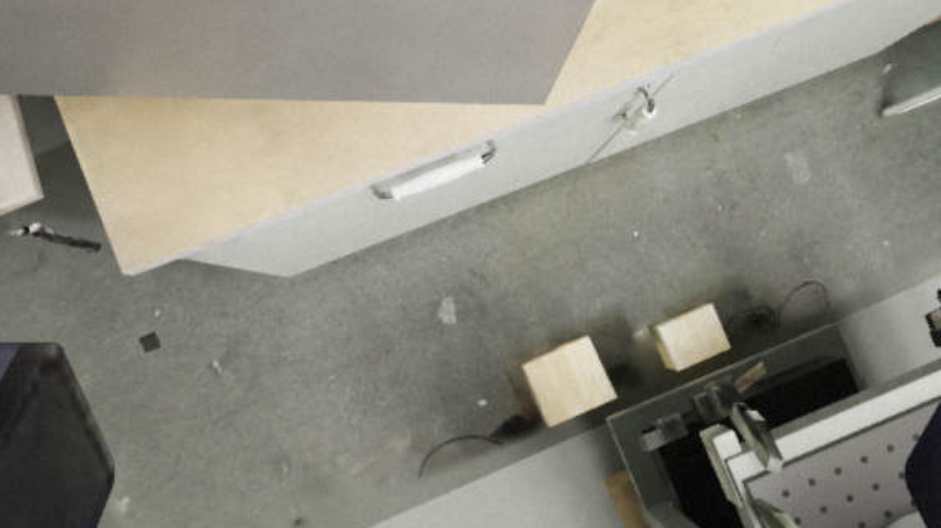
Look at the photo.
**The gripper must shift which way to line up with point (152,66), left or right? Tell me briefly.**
left

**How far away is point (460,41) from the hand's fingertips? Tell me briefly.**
248mm away.

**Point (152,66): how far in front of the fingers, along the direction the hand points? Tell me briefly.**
Point (152,66) is 264mm ahead.

